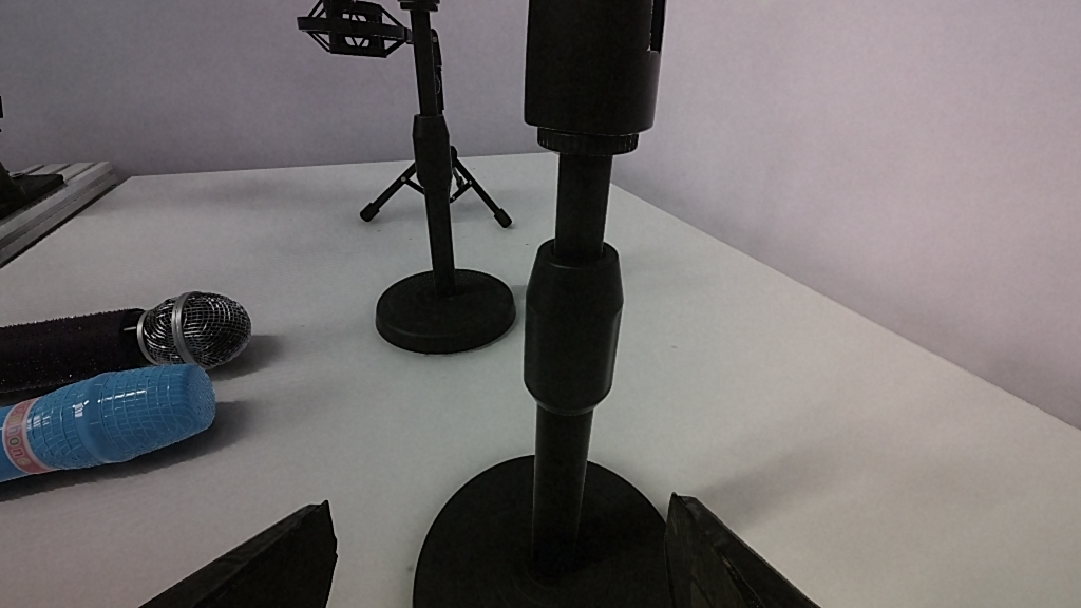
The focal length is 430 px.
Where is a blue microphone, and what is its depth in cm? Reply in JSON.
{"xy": [114, 417], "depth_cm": 20.2}
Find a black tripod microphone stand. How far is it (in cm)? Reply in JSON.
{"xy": [372, 26], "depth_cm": 37.3}
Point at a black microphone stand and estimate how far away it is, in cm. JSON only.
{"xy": [432, 323], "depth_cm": 31.0}
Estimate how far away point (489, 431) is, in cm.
24.8
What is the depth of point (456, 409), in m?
0.262
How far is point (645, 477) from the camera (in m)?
0.224
